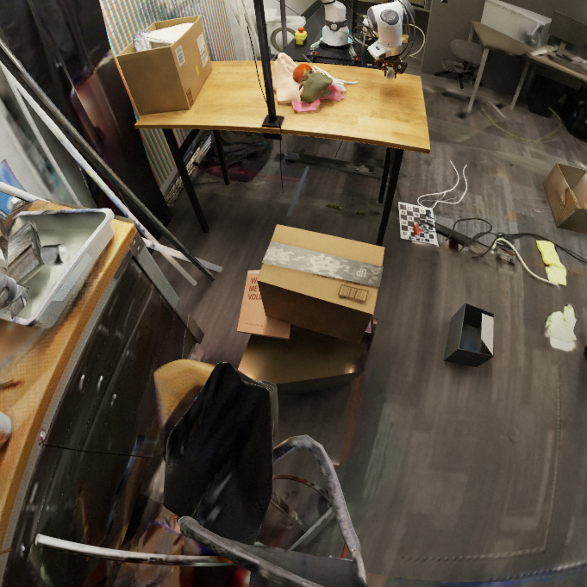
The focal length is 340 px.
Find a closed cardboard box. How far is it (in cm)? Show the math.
Pixel: (311, 295)
Endpoints: (260, 270), (376, 296)
Size in pixels = sqrt((376 - 260)^2 + (296 - 270)^2) = 119 px
Actual size ≈ 32.7 cm
Depth = focal length * actual size / size in pixels = 340 * 32.7 / 119 = 93.4 cm
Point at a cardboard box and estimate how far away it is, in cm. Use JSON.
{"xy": [190, 66], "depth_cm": 123.4}
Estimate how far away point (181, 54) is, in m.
1.144
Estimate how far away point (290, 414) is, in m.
1.475
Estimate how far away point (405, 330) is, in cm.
165.2
